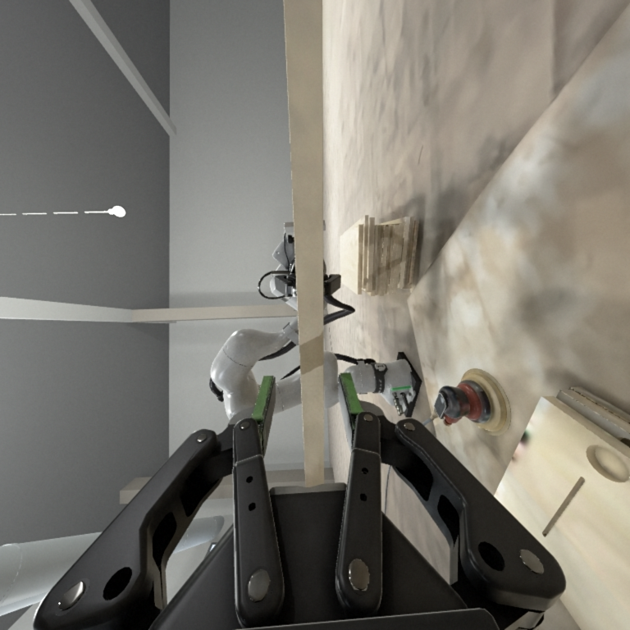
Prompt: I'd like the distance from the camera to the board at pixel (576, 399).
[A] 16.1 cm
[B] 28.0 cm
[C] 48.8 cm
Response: B

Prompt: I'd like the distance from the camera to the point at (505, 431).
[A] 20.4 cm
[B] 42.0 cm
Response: B

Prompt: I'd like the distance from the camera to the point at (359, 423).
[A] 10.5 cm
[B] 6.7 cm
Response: A

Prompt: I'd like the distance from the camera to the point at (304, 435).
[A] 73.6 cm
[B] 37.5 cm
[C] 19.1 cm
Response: C

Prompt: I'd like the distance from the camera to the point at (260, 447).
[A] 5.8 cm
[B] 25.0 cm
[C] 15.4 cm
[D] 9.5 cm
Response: D

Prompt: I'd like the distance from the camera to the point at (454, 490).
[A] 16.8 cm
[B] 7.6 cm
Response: B

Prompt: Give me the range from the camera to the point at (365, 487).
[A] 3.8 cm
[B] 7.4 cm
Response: B

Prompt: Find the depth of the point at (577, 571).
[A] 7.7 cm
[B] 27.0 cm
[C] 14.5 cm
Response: B

